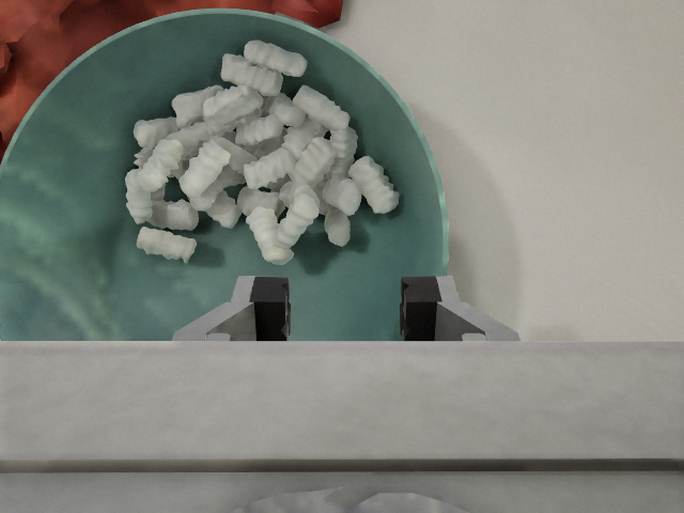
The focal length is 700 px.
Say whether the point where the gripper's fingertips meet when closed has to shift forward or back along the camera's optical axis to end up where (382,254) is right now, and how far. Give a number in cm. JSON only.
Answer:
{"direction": "forward", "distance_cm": 9.3}

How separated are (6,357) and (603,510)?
118 mm

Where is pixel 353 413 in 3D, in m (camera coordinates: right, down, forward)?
(0.002, 0.029, 0.130)

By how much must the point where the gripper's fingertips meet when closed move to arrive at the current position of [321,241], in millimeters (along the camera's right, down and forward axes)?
(-10, -18, 104)

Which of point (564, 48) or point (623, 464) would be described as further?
point (564, 48)

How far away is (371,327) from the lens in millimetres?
293

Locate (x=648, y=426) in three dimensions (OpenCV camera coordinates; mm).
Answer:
(55, 31, 127)

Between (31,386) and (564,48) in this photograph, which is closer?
(31,386)

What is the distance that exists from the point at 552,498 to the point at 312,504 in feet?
0.146

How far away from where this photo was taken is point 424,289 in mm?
190

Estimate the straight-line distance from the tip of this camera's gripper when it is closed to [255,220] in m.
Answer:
0.090

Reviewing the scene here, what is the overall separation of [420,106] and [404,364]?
0.626 ft

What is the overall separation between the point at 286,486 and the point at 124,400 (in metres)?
0.038

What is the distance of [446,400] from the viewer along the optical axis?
0.437 ft

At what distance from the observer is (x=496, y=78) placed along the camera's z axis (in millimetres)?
307

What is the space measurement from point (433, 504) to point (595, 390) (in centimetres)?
5.5

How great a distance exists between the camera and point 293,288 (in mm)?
309

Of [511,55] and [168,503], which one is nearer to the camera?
[168,503]

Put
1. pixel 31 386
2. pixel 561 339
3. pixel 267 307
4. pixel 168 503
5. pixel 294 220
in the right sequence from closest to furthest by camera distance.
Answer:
pixel 168 503 → pixel 31 386 → pixel 267 307 → pixel 294 220 → pixel 561 339

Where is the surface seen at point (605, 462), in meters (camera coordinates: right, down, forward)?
(0.045, 0.035, 0.120)

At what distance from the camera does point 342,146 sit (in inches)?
11.09

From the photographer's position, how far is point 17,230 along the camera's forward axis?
274mm

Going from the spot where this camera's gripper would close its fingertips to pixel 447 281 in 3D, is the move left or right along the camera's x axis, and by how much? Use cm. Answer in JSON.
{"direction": "right", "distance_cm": 2.8}

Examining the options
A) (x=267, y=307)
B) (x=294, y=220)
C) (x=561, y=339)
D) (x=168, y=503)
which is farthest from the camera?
(x=561, y=339)

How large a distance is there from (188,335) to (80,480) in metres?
0.053

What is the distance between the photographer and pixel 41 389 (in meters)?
0.136

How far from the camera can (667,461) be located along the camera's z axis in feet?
0.392
